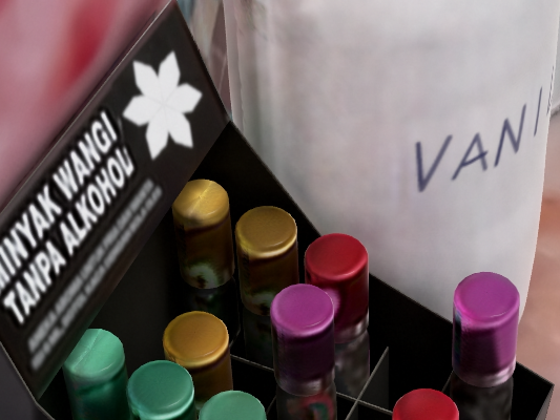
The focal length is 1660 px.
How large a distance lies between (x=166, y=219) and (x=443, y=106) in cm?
8.5

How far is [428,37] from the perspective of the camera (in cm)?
41.0

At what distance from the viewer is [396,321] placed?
471 millimetres

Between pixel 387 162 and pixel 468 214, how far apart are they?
34 mm

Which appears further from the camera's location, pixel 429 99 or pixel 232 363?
pixel 232 363

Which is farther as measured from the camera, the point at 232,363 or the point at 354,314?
the point at 232,363

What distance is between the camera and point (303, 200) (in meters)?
0.460

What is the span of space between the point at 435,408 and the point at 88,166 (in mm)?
101

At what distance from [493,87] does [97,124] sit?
0.106 metres

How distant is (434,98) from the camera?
42.4 centimetres

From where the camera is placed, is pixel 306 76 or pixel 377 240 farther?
pixel 377 240

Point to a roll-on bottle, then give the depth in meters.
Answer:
[493, 314], 0.420 meters

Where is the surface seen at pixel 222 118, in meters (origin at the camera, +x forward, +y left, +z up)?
(0.438, 0.015, 0.024)

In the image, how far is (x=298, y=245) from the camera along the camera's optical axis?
46.7 centimetres

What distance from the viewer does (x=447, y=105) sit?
0.427 m

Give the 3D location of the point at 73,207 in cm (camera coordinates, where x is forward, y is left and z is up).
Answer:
(38.6, 4.8, 0.1)

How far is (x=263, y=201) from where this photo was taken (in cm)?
45.9

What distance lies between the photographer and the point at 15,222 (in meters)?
0.369
